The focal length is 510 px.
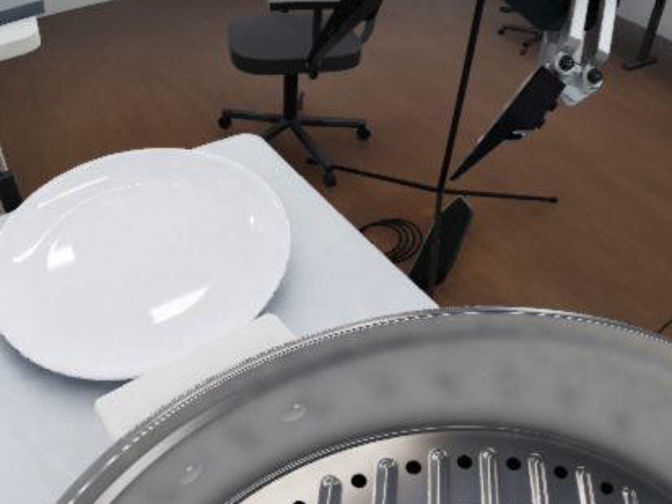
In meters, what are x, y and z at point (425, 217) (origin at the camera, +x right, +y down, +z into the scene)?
(0.310, -0.120, 1.737)

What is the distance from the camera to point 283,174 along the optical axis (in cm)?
59.3

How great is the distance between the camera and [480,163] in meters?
2.00

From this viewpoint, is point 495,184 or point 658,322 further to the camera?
point 495,184

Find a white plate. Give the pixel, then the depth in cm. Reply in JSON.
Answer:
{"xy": [113, 273], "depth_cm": 45.5}

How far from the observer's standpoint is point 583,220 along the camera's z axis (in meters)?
1.77

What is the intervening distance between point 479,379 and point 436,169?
5.979 ft

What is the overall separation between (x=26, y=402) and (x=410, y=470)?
312 mm

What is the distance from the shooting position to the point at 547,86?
0.585 ft

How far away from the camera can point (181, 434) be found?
0.481ft

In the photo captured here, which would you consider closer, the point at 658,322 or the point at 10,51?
the point at 10,51

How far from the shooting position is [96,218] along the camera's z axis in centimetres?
50.8

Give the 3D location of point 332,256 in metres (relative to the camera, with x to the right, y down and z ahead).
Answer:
(-0.003, 0.004, 0.501)

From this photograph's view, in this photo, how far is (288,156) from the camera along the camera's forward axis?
1955 mm

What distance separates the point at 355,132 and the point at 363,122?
0.11 meters

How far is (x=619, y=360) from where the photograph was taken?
174 millimetres

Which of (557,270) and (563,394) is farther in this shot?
(557,270)

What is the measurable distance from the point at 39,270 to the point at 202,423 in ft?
1.28
